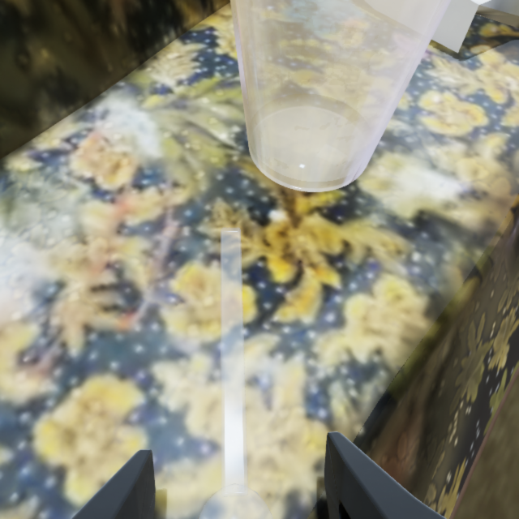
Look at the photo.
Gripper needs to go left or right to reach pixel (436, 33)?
right
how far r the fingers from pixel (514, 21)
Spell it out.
two hundred fifty-one millimetres
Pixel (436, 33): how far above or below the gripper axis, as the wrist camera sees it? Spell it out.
one hundred nine millimetres up
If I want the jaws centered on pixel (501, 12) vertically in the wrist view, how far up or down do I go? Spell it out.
one hundred eighteen millimetres up
